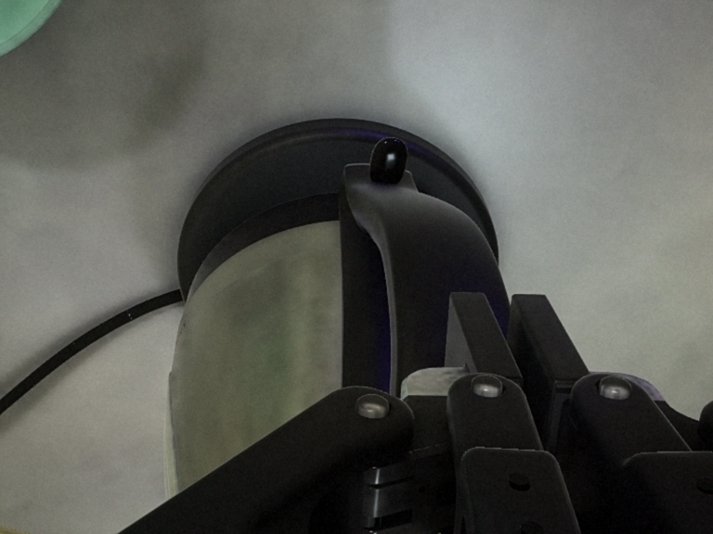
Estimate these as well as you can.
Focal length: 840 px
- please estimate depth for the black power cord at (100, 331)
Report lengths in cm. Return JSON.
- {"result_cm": 44.4}
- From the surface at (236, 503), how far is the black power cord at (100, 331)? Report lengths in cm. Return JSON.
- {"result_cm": 36.3}
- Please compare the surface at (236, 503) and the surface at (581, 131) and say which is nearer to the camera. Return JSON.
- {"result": "surface at (236, 503)"}
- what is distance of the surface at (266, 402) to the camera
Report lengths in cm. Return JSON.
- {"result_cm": 28.6}
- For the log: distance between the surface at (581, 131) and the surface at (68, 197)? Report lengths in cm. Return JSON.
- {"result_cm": 24.7}
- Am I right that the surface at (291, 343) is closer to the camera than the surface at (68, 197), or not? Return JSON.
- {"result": true}
